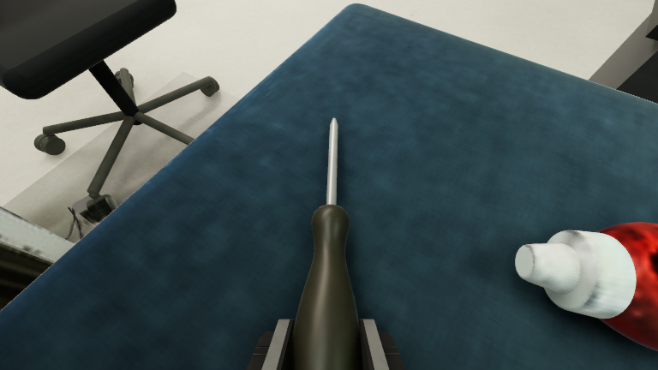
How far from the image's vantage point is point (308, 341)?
11.5 cm

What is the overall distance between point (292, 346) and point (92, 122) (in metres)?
1.248

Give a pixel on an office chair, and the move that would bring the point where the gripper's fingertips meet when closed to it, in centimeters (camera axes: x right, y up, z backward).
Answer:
(79, 44), offset (-55.3, 38.3, -52.1)

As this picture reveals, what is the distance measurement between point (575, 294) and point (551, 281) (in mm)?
11

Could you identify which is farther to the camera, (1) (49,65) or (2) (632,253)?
(1) (49,65)

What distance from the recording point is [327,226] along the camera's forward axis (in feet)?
0.495

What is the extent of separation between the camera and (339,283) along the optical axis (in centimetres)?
13.2

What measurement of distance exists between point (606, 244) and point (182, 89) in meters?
1.261

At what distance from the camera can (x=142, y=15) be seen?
2.398 feet

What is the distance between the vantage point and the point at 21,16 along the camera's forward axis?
68.4cm

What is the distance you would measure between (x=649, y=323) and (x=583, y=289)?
2.6 centimetres

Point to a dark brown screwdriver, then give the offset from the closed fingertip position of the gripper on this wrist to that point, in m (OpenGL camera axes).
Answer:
(317, 315), offset (-0.004, 0.018, 0.008)

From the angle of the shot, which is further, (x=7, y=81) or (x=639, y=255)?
(x=7, y=81)

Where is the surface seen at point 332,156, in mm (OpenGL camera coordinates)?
(2, 19, -189)

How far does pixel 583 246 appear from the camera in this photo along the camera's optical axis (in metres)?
0.134

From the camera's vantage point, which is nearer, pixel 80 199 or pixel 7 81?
pixel 7 81

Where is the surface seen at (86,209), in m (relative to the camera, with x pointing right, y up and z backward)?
(-0.764, -0.077, -0.924)

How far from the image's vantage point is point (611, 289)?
124 millimetres

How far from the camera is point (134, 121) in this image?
1034 mm
